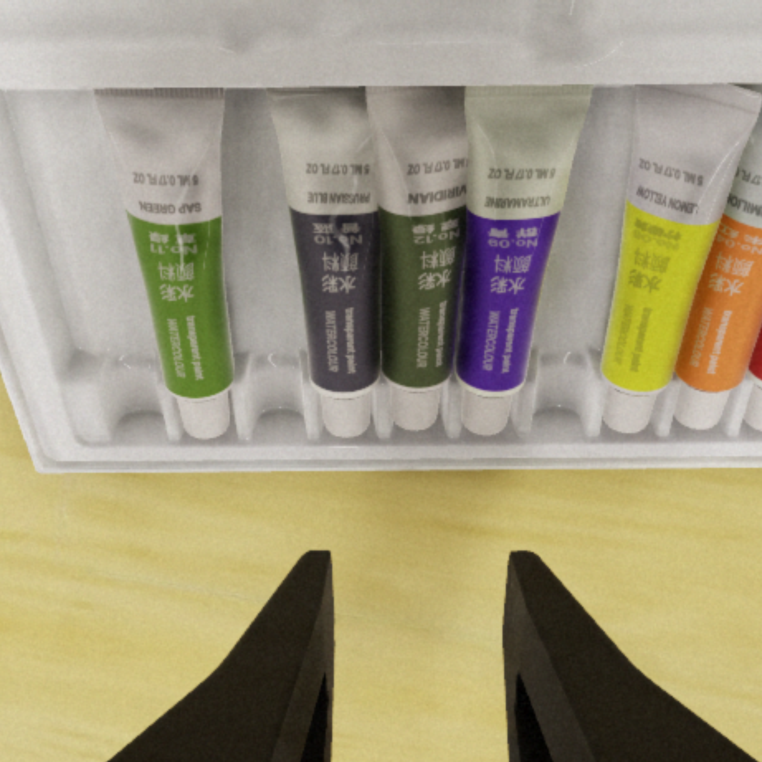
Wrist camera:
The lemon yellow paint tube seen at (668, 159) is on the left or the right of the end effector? right
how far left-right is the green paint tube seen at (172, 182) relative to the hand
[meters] 0.04 m left
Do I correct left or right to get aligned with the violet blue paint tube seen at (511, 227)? right
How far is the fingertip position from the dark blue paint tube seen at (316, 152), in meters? 0.07 m
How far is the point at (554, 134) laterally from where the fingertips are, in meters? 0.02 m right
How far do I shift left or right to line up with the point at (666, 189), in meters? 0.04 m right
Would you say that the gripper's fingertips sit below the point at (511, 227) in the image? yes
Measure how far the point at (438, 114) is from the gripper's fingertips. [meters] 0.07 m
